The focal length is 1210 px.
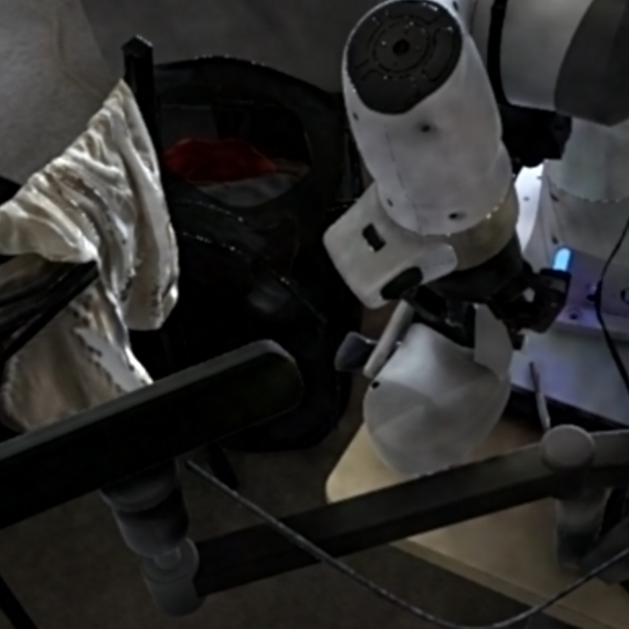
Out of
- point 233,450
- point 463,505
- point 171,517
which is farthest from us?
point 233,450

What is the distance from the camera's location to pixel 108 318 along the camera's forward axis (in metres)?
1.457

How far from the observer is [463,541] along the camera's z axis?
107.4cm

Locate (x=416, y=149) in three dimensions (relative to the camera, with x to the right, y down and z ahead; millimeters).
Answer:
(58, -94, 686)

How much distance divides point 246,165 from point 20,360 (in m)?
0.564

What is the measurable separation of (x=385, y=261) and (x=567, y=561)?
37.7 centimetres

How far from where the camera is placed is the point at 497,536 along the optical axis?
1.074 meters

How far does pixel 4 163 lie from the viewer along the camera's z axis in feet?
8.565

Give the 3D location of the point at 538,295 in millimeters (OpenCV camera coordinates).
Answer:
(162, -13, 866)

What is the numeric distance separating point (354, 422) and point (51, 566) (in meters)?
0.552

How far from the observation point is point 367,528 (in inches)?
24.18

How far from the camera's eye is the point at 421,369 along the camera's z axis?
3.201 feet

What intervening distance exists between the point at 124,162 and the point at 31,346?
11.24 inches

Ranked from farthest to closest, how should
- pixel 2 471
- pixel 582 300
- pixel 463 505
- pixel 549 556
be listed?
pixel 582 300 → pixel 549 556 → pixel 463 505 → pixel 2 471

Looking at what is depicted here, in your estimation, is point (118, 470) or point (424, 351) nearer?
point (118, 470)

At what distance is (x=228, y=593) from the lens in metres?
1.888

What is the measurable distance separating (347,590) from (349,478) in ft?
2.593

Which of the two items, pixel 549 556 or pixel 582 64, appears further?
pixel 549 556

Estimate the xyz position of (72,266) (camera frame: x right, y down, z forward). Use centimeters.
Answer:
(-26.1, -5.2, 131.0)

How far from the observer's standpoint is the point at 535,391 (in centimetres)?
112.3

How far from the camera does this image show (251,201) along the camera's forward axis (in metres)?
1.815

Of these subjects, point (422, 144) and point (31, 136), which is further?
point (31, 136)

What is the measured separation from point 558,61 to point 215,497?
1412 millimetres
